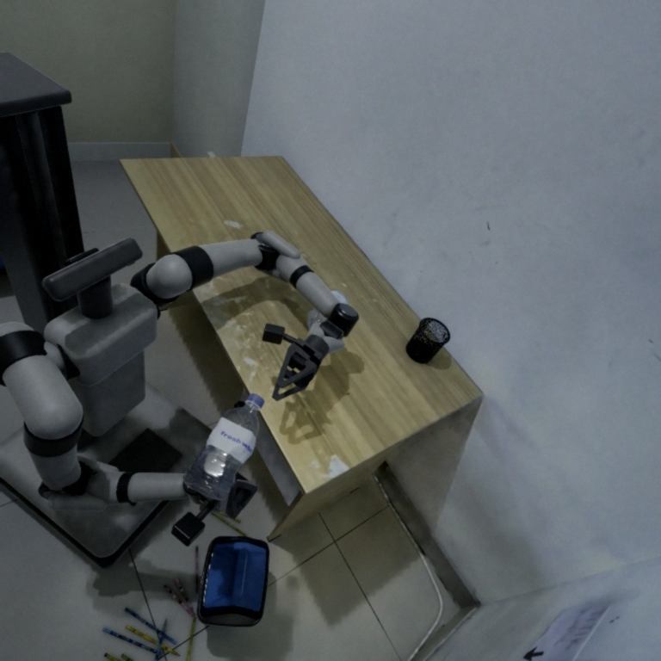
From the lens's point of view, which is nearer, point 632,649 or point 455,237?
point 632,649

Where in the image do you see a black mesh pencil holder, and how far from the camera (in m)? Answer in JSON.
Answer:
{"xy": [416, 352], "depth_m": 1.159}

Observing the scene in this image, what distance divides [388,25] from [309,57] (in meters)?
0.377

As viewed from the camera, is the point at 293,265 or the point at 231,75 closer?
the point at 293,265

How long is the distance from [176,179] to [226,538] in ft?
3.668

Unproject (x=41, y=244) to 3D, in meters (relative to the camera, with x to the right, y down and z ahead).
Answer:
(-0.500, -0.148, 0.722)

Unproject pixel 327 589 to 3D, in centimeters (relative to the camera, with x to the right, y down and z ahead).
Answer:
(-1.0, 86.8, 140.0)

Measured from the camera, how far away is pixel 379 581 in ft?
4.808

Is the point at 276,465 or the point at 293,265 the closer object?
the point at 293,265

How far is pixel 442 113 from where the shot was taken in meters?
1.063

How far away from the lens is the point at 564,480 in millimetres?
1050

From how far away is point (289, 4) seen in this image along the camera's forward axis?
56.00 inches

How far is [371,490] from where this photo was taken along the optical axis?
1.672m

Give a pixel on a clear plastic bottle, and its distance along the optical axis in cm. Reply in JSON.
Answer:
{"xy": [222, 465], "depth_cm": 69.4}

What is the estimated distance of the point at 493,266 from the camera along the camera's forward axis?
3.467 ft

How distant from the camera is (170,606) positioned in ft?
4.080

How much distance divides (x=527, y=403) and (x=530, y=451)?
13.7cm

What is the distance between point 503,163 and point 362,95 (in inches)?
20.92

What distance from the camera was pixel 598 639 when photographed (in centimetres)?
77.5
